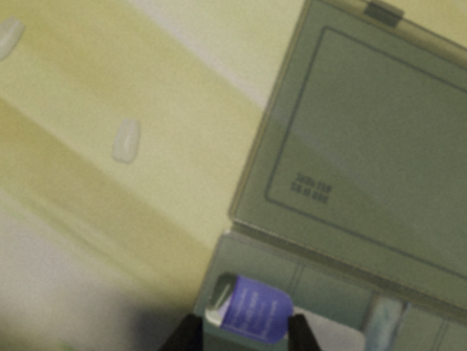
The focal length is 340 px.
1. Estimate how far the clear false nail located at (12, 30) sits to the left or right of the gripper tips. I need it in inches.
In the left-right direction, the clear false nail located at (12, 30) is displaced from the claw by 4.7 in to the left.
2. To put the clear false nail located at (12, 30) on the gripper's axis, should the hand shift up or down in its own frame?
For pointing at the clear false nail located at (12, 30), the required vertical shift in the end effector's frame is up.
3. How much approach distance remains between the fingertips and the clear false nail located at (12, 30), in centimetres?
Measured along the approach axis, the fingertips are short of the clear false nail located at (12, 30) by 3.4 cm.
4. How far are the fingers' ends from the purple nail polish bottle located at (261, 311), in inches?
The gap from the gripper tips to the purple nail polish bottle located at (261, 311) is around 0.8 in.
